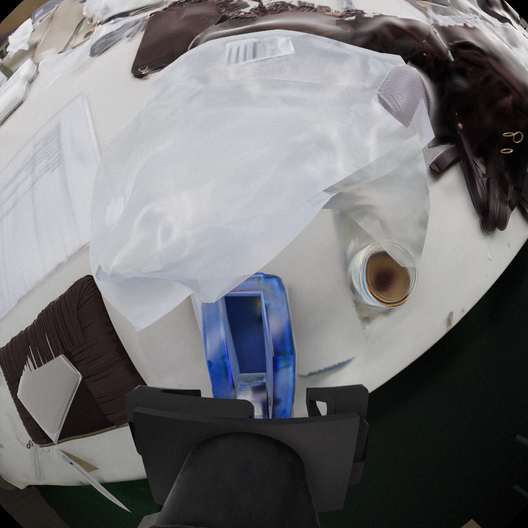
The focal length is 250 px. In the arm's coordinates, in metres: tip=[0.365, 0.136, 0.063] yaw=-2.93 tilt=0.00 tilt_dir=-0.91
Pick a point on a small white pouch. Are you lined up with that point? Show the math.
Small white pouch: at (54, 386)
Going straight down, the gripper lands at: (253, 393)
Gap right in the picture: about -0.254 m
Gap up in the picture: about -0.041 m (measured in the arm's xy plane; from this camera angle, the point appears above the landing spot)
Picture right, in the arm's axes = (cos(yaw), sin(yaw)) = (cos(-2.93), sin(-2.93)) = (-0.978, -0.210)
Picture up, in the arm's axes = (-sin(yaw), cos(yaw)) = (0.210, -0.978)
Move = gap right * picture right + gap up * picture up = -0.254 * (-0.978, -0.210) + (-0.041) * (0.210, -0.978) = (0.240, 0.093) m
New position = tip + move = (0.365, 0.136) + (0.240, 0.093) = (0.605, 0.229) m
Length of the move = sqrt(0.240^2 + 0.093^2) = 0.257 m
Lined up (within 0.02 m)? 0.257 >= 0.02, so no
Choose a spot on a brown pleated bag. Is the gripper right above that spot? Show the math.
Brown pleated bag: at (75, 318)
Going straight down, the gripper lands at: (253, 393)
Gap right in the picture: about -0.202 m
Gap up in the picture: about 0.054 m
Picture right, in the arm's axes = (cos(yaw), sin(yaw)) = (cos(-2.93), sin(-2.93)) = (-0.978, -0.210)
Picture up, in the arm's axes = (-sin(yaw), cos(yaw)) = (0.210, -0.978)
Move = gap right * picture right + gap up * picture up = -0.202 * (-0.978, -0.210) + 0.054 * (0.210, -0.978) = (0.209, -0.010) m
New position = tip + move = (0.365, 0.136) + (0.209, -0.010) = (0.574, 0.126) m
Length of the move = sqrt(0.209^2 + (-0.010)^2) = 0.209 m
Lined up (within 0.02 m)? 0.209 >= 0.02, so no
